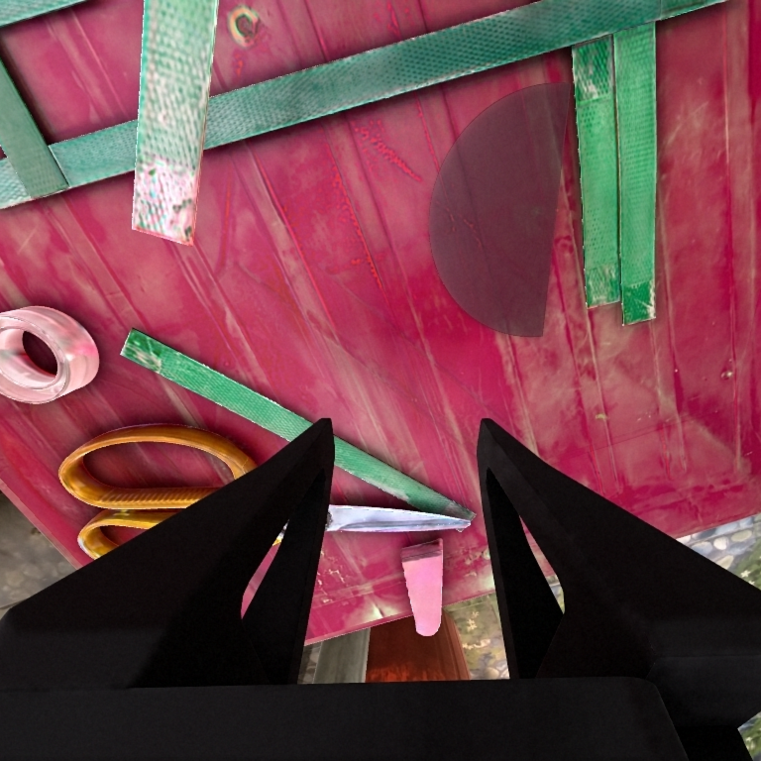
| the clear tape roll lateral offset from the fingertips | left 174 mm |
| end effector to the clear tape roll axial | 59 mm |
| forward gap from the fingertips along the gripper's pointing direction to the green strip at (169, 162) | 22 mm |
